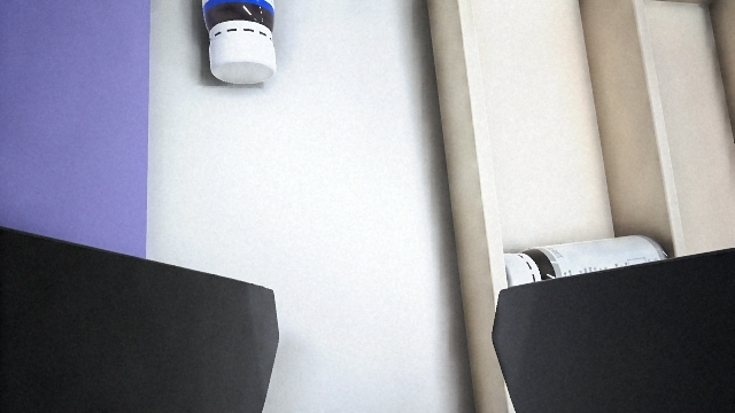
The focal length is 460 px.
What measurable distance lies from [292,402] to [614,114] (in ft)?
0.604

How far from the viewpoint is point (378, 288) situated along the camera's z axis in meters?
0.177

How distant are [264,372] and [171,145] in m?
0.112

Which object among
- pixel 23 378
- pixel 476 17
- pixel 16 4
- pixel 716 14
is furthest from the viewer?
pixel 716 14

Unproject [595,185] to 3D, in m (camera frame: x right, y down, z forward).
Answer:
(0.105, -0.010, 0.212)

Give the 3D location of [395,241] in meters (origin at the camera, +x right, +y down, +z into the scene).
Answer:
(0.011, 0.014, 0.181)

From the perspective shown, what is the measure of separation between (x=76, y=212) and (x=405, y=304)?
4.65 inches

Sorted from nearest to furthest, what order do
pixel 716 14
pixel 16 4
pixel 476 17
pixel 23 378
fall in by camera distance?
pixel 23 378
pixel 16 4
pixel 476 17
pixel 716 14

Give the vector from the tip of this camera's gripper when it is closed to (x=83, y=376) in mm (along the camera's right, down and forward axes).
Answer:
(-21, -8, -53)

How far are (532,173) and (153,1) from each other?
6.45 inches

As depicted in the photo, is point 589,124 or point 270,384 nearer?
point 270,384

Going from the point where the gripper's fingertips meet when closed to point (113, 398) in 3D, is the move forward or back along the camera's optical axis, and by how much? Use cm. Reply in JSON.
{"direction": "back", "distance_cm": 5.0}

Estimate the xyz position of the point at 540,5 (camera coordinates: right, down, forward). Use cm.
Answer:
(8.0, -9.3, 21.4)

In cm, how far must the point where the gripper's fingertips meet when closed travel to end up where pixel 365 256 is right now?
9.4

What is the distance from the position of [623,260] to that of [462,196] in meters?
0.069

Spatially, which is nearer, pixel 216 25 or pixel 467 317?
pixel 216 25

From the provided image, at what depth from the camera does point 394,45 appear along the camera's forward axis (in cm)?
19.0

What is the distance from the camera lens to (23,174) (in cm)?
14.3

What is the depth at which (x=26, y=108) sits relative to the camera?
0.145 m

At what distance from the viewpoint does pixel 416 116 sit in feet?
0.622

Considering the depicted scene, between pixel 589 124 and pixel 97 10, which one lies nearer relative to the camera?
pixel 97 10

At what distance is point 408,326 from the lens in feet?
0.587

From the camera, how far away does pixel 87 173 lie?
148 mm

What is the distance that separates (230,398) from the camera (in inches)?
2.22

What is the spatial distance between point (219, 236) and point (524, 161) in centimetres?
13.0

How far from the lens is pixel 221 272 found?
0.160 m

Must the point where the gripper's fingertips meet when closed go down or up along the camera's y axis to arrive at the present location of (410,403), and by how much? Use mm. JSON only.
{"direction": "down", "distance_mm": 56}
